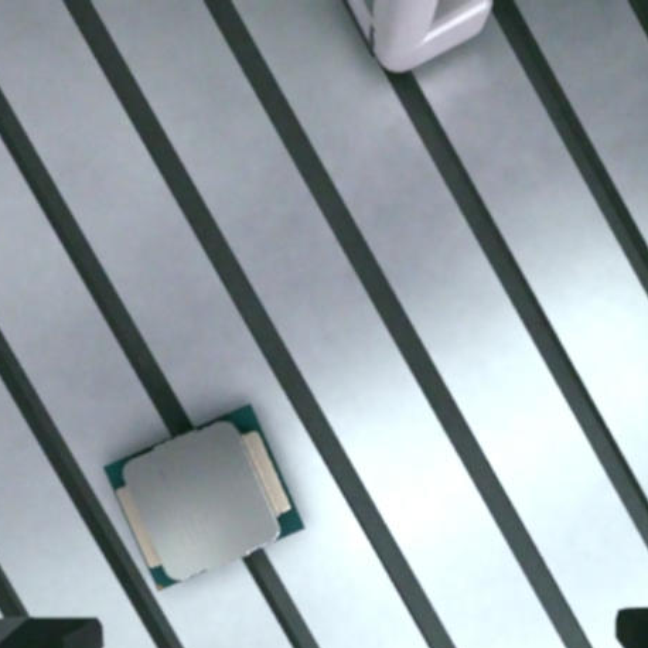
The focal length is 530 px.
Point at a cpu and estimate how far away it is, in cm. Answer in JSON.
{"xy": [170, 515], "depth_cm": 17.3}
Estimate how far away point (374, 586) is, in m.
0.18
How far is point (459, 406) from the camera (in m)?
0.18
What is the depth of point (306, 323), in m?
0.18
